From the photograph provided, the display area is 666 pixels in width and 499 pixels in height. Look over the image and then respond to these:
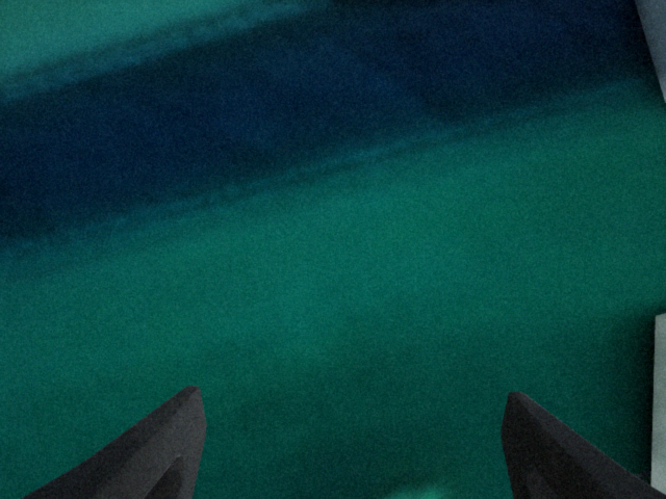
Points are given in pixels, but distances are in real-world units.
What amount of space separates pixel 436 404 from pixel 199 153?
16.6cm

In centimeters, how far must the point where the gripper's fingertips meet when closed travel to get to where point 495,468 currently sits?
10.6

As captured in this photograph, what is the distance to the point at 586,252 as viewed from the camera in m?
0.20

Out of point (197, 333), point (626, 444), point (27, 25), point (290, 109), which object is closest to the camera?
point (626, 444)

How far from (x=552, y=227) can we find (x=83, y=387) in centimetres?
22.4

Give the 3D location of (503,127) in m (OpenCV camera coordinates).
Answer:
(0.080, -0.058, 0.217)

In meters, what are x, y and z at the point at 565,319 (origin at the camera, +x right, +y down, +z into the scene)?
(0.096, 0.029, 0.191)

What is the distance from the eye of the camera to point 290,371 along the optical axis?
7.93 inches

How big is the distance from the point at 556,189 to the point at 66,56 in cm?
27.5

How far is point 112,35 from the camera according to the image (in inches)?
10.45

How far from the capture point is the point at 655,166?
0.20m

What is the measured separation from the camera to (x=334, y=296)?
8.16 inches

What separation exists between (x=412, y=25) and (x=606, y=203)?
12.9cm

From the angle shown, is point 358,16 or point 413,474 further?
point 358,16

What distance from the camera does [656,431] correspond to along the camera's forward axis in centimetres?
17.1

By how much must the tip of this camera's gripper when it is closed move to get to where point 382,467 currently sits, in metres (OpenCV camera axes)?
(0.016, 0.051, 0.079)

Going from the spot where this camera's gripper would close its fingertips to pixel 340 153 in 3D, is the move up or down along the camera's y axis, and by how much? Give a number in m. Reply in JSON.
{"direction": "up", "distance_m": 0.084}

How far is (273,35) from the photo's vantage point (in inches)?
9.82

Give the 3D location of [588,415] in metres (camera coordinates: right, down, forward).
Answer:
(0.100, 0.065, 0.181)

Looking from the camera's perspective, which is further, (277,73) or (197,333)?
(277,73)

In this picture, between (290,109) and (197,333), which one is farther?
(290,109)

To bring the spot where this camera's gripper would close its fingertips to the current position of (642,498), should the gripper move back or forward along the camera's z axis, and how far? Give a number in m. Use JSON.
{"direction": "back", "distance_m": 0.043}

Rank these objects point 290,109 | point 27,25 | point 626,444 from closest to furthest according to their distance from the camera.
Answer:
point 626,444
point 290,109
point 27,25

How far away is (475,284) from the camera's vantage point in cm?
20.0

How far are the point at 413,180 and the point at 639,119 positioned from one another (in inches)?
4.12

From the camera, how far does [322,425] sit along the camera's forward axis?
0.636 feet

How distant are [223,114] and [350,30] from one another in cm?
8.0
